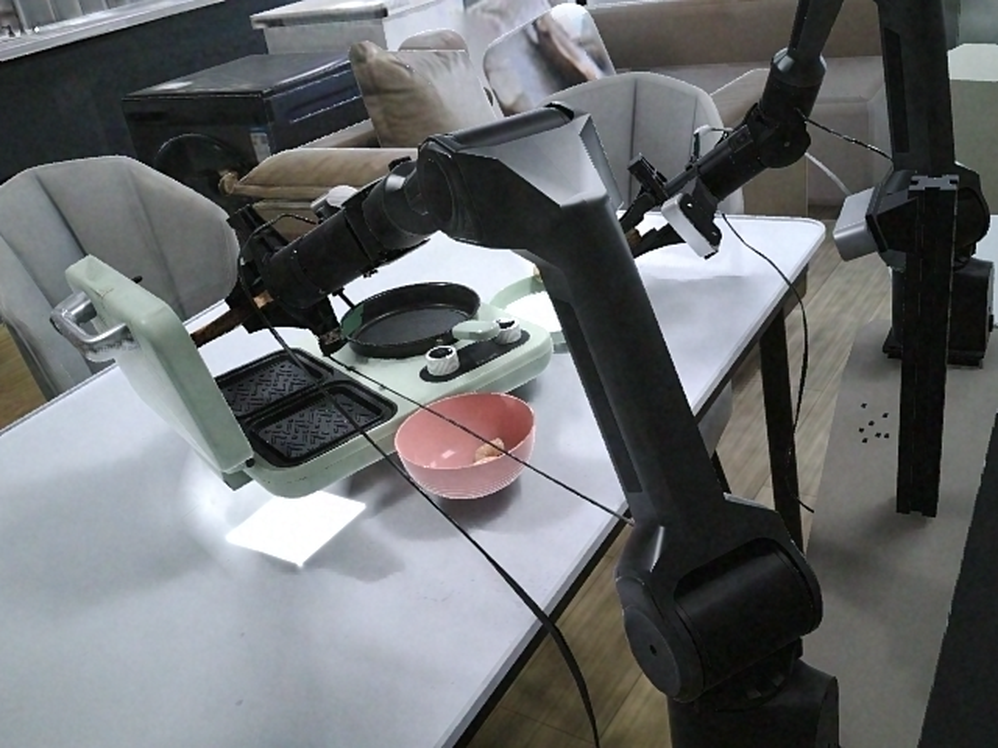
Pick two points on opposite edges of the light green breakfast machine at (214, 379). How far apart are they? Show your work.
True size ≈ 31.9 cm
Edge pixels: (81, 259), (330, 484)
Size in pixels = sqrt((330 - 81)^2 + (484 - 259)^2) = 336 px
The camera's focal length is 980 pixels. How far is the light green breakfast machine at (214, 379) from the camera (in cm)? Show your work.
Distance from the camera = focal length * true size / size in pixels = 980 * 31.9 / 336 = 93.0 cm
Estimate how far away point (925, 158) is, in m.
0.911
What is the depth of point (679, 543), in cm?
51.2
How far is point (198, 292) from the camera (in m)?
1.891
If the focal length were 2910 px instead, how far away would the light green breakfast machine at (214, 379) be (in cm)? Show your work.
Distance from the camera = focal length * true size / size in pixels = 2910 * 31.9 / 336 = 276.3 cm
